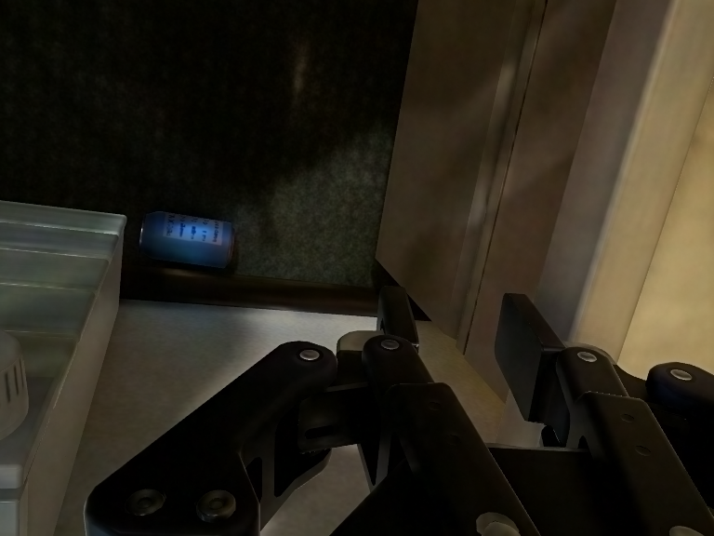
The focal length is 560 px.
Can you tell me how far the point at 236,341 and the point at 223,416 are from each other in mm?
587

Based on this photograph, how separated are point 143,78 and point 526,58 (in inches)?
19.71

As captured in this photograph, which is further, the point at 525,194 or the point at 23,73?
the point at 23,73

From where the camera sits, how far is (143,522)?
0.073m

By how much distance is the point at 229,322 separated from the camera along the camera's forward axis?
27.97 inches

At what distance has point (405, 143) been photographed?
719mm

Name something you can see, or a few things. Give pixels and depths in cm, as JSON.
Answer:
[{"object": "blue can", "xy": [189, 244], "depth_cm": 75.1}]

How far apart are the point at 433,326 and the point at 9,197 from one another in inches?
23.94

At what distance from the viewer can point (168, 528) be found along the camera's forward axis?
73 millimetres

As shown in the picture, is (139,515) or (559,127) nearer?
(139,515)

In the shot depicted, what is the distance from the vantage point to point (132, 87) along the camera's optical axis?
0.729 meters

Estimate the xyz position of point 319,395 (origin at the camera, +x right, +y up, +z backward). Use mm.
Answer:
(-8, -26, -115)

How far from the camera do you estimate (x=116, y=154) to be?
29.58 inches

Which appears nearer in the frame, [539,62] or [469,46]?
[539,62]

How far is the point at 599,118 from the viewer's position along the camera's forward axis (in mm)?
149

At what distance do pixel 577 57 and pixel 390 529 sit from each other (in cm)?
40.7

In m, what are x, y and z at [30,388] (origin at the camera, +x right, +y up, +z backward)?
(-0.162, -0.060, -0.277)

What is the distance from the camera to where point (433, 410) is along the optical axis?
0.093 m
